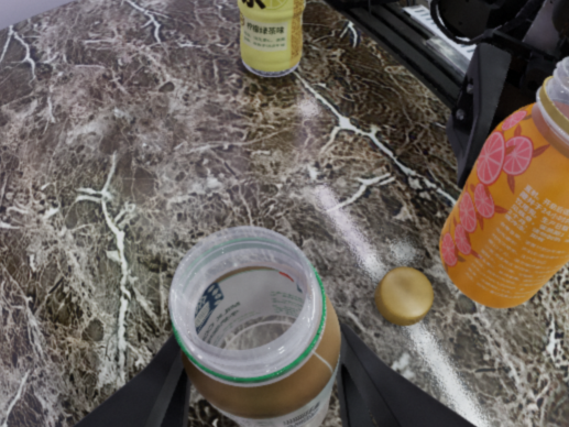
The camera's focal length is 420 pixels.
nearer the camera? the yellow tea bottle at pixel (x=278, y=12) or the coffee bottle at pixel (x=291, y=339) the coffee bottle
I'm wondering how far the spot at (x=499, y=292) is from the yellow tea bottle at pixel (x=278, y=12). (in mm) approximately 286 mm
Please compute the straight-line distance between the coffee bottle at pixel (x=291, y=339) and the bottle cap at pixel (x=403, y=293). (in mm) approximately 195 mm
Depth to the spot at (x=499, y=292), please. (in mm) approximately 176 mm
distance from camera to the bottle cap at pixel (x=403, y=293) (mm)? approximately 269 mm
Let me know the depth of the spot at (x=340, y=358). (in mm) approximately 139 mm
Which is the more faraway one, the spot at (x=416, y=96) or the spot at (x=283, y=167)? the spot at (x=416, y=96)
Please tell me the depth of the spot at (x=350, y=348) as seen from the camera. (in mm) approximately 125 mm
